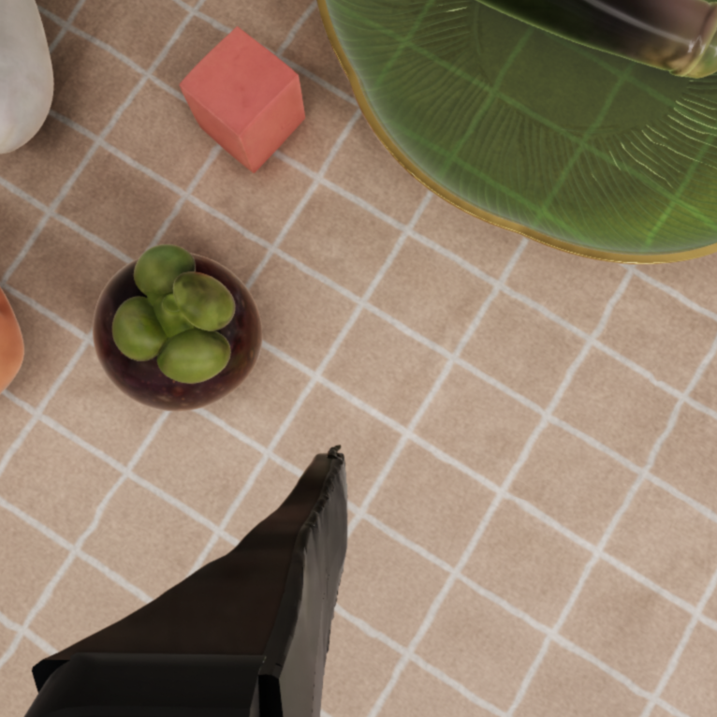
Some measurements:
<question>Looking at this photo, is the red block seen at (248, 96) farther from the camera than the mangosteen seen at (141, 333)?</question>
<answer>yes</answer>
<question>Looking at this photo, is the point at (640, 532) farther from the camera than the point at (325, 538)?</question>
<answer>yes</answer>
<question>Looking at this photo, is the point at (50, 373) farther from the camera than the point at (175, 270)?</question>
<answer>yes</answer>
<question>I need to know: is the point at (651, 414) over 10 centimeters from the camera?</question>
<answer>yes</answer>
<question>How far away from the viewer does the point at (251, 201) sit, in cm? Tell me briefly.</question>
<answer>About 25.7 centimeters from the camera.</answer>
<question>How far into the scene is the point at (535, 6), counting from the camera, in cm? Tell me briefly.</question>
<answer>Roughly 23.4 centimeters from the viewpoint.</answer>
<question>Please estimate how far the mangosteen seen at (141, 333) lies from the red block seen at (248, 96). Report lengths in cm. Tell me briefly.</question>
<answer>Around 10.9 centimeters.</answer>
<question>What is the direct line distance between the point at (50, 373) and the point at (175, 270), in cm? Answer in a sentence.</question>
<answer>It's about 10.0 centimeters.</answer>
